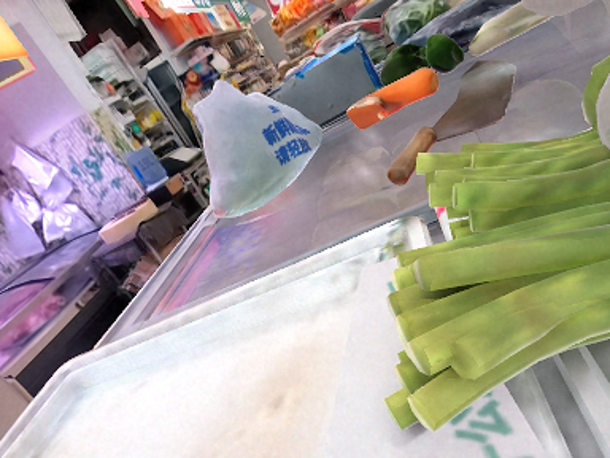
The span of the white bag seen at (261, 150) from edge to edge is 21.7 centimetres.
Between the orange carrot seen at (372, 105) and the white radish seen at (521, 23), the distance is 32.1 centimetres.
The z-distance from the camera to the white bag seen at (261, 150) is 79.7 centimetres.
